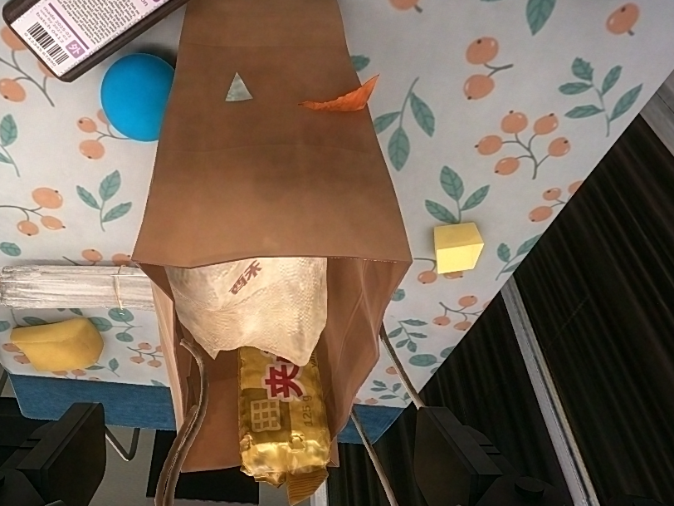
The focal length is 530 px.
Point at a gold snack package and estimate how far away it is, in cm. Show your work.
Pixel: (297, 442)
Endpoints: (238, 426), (327, 424)
Apparent size = √((327 - 238)² + (426 - 424)²) = 89 px
Real size ≈ 5.3 cm
Distance from the camera = focal length · real size / apparent size = 530 · 5.3 / 89 = 31.6 cm
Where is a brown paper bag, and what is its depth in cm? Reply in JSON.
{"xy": [283, 194], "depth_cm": 21.6}
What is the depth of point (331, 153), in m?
0.234
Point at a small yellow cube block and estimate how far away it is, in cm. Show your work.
Pixel: (454, 238)
Endpoints: (435, 250), (483, 244)
Apparent size = √((483 - 435)² + (250 - 244)²) = 48 px
Real size ≈ 4.5 cm
Distance from the camera = focal length · real size / apparent size = 530 · 4.5 / 48 = 49.7 cm
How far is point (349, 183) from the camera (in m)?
0.222
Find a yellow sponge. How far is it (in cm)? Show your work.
Pixel: (73, 335)
Endpoints: (23, 352), (102, 339)
Apparent size = √((102 - 23)² + (352 - 339)²) = 80 px
Real size ≈ 9.7 cm
Distance from the camera = focal length · real size / apparent size = 530 · 9.7 / 80 = 64.3 cm
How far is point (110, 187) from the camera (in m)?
0.497
